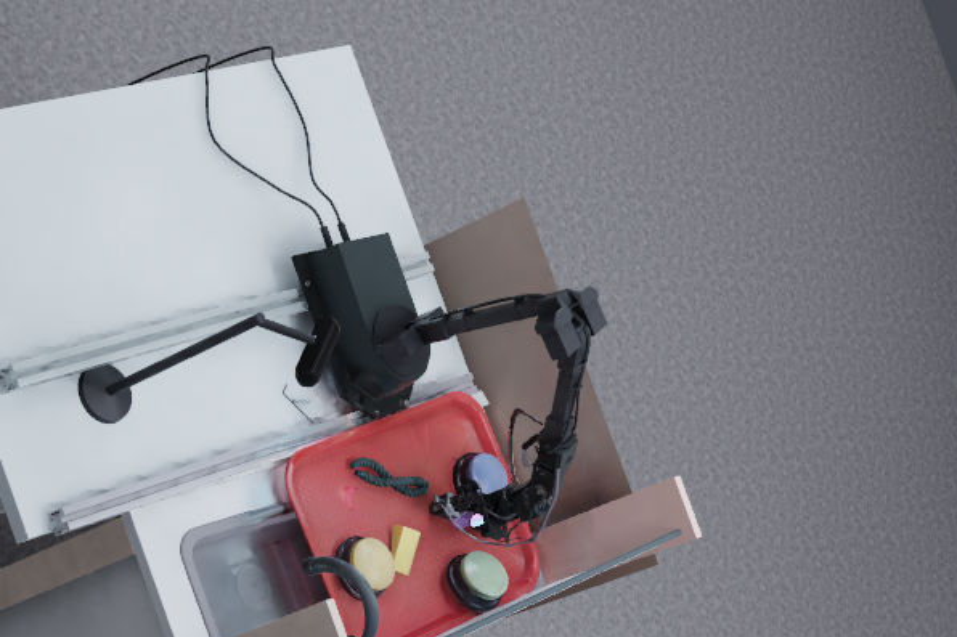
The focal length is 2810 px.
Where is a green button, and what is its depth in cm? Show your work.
Location: (484, 594)
Edges: (454, 557), (499, 602)
Size in the image = sqrt((499 - 454)^2 + (602 - 557)^2) = 64 px
True size: about 8.8 cm
Distance from the camera = focal length * true size / size in the image = 2810 * 8.8 / 64 = 386.4 cm
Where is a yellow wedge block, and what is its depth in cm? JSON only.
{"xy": [403, 544], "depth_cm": 379.9}
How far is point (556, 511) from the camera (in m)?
4.006
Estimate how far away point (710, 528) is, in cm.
550.9
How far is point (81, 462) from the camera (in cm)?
348.8
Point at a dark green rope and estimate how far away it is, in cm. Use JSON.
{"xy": [382, 472], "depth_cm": 381.8}
